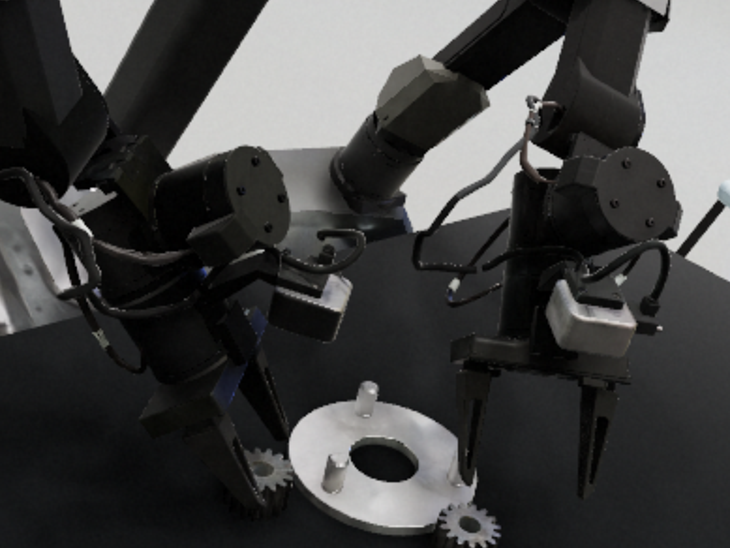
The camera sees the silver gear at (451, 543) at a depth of 616 millimetres.
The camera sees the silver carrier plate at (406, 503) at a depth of 658 millimetres.
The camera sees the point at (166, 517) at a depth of 616 millimetres.
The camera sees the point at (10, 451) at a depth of 641 millimetres.
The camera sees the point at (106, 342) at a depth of 602 millimetres.
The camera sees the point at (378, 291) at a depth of 928 millimetres.
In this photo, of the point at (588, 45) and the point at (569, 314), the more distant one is the point at (588, 45).
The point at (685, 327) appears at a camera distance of 998 millimetres.
